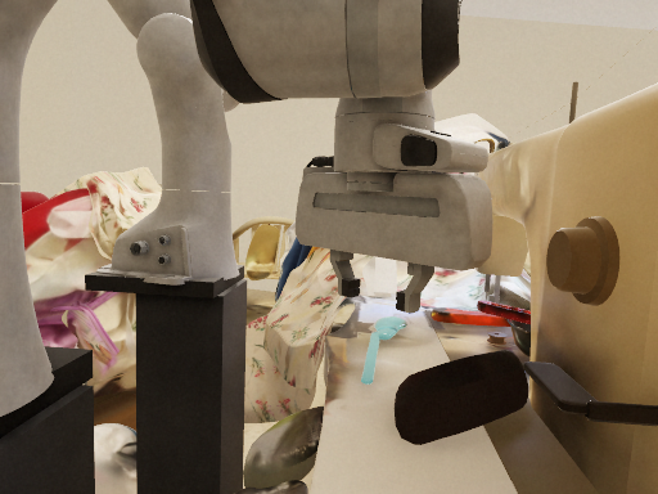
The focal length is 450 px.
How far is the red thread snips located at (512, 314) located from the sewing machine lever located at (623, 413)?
0.274 meters

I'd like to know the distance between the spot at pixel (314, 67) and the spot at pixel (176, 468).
0.688 meters

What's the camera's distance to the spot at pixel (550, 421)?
0.314 meters

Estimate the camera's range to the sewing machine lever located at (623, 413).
0.210 meters

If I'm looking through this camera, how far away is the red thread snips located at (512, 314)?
0.478 meters

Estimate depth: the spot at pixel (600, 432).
0.249 meters

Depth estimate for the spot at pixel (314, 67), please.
0.287 meters

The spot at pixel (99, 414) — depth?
1.207 meters

